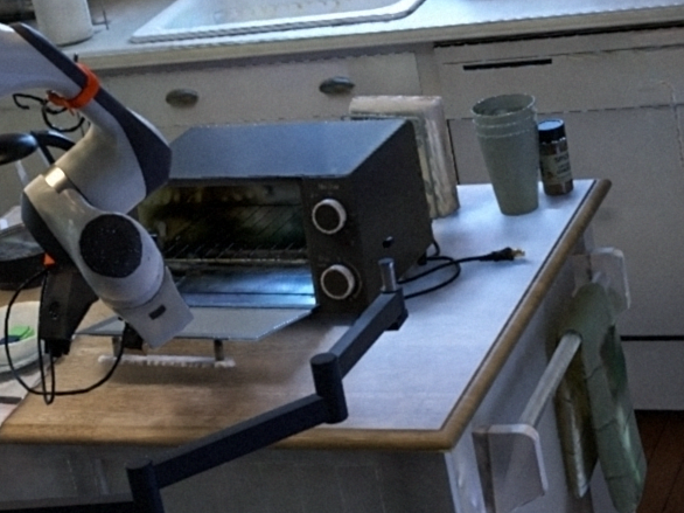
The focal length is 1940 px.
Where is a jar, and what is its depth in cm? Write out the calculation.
Pixel: (548, 148)
Edge pixels: (548, 120), (559, 196)
Apparent size = √((559 − 548)² + (196 − 120)²) = 77 px
True size ≈ 11.0 cm
Distance = focal length × true size / apparent size = 1940 × 11.0 / 77 = 277.1 cm
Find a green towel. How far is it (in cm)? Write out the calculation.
Pixel: (616, 437)
Edge pixels: (573, 297), (616, 511)
Apparent size = √((616 − 573)² + (511 − 297)²) = 218 px
True size ≈ 30.5 cm
Distance = focal length × true size / apparent size = 1940 × 30.5 / 218 = 271.4 cm
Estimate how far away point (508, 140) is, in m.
2.717
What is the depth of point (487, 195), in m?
2.880
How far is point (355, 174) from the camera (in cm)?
249.2
